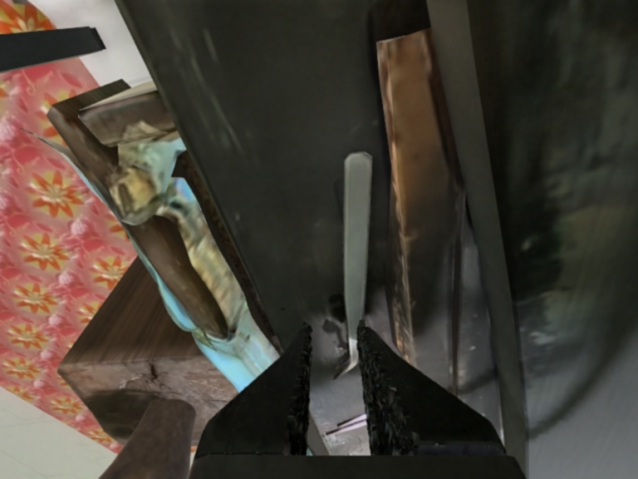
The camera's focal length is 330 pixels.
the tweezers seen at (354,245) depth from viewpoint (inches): 5.3
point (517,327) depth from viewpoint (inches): 3.9
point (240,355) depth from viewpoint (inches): 8.7
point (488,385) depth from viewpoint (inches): 6.3
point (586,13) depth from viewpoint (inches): 2.1
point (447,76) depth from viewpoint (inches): 3.1
